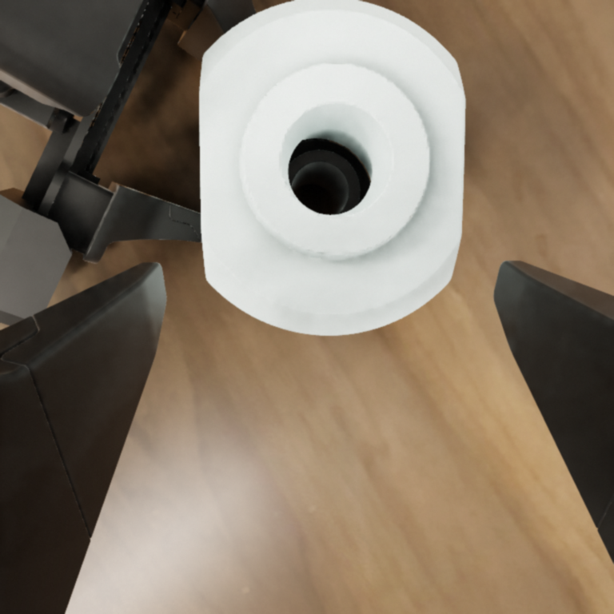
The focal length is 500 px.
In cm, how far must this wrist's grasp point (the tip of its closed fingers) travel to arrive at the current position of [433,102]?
5.9

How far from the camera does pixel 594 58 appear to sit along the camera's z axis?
233 mm

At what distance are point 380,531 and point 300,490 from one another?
4.5 centimetres

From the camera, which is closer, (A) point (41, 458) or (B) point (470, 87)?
(A) point (41, 458)

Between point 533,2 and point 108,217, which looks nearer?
point 108,217

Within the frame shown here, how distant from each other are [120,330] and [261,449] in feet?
0.533

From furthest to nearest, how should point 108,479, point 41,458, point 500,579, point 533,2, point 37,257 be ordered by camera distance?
1. point 500,579
2. point 533,2
3. point 37,257
4. point 108,479
5. point 41,458

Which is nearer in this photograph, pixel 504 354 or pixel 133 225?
pixel 133 225

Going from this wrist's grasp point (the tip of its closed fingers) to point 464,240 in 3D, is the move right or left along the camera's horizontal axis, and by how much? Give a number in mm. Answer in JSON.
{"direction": "right", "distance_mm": 69}

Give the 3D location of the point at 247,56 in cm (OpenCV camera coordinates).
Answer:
(-1.6, -6.5, 13.0)

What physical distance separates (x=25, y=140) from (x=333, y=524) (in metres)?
0.230

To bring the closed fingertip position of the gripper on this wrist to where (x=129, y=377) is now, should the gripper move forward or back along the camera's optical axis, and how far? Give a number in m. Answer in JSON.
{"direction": "back", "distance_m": 0.022}

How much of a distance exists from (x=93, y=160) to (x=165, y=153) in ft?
0.157

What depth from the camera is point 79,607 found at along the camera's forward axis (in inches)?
9.47

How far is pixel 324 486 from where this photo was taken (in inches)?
9.55

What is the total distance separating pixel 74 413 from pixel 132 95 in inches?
7.40

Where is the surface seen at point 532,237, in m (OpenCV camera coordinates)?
(0.108, -0.034, 0.238)

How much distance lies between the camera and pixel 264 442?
0.784 ft

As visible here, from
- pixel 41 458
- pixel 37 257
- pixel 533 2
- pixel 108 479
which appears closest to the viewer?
pixel 41 458

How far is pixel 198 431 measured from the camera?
23.7 centimetres

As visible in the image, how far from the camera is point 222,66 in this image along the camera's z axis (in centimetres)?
13.0

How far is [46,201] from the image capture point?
16.2cm

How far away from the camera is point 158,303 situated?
0.110 meters

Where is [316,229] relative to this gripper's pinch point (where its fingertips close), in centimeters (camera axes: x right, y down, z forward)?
(-0.3, -1.4, 1.0)

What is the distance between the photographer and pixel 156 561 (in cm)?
24.1

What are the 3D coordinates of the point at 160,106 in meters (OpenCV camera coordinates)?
(-0.066, -0.090, 0.224)

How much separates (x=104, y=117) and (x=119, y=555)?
19.9 cm
